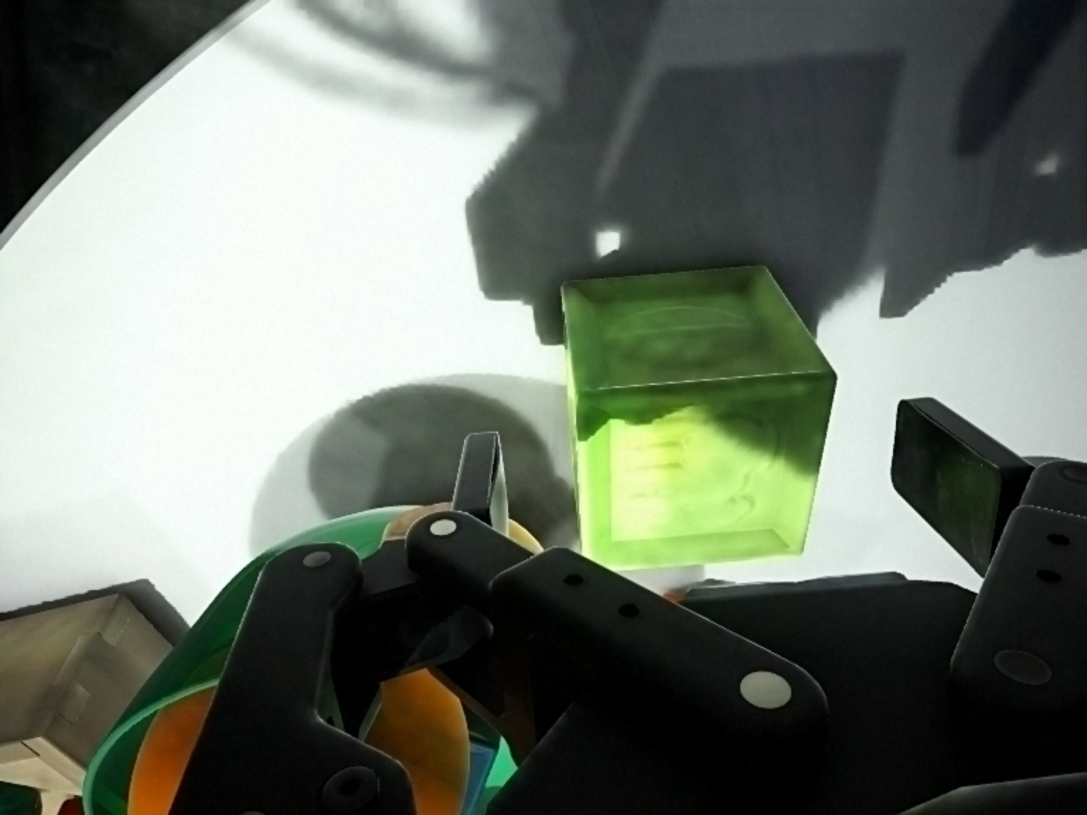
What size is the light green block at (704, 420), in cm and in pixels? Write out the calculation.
Physical size ≈ 7.4 cm
Edges: (692, 271), (716, 563)
Apparent size = √((716 - 692)² + (563 - 271)²) = 293 px
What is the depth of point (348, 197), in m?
0.18
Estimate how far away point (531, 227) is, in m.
0.19
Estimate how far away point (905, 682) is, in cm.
8.1
